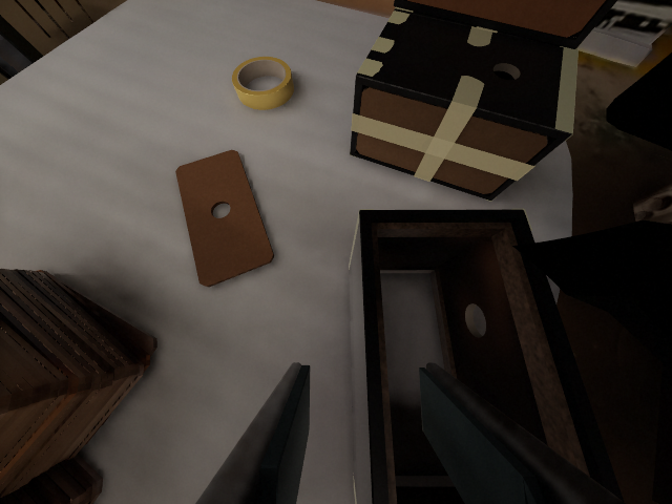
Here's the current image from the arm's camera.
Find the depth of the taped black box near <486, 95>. 20.9 cm
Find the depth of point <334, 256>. 26.8 cm
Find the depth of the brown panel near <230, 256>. 26.2 cm
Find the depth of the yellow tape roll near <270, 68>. 37.3 cm
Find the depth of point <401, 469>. 19.7 cm
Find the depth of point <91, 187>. 30.5 cm
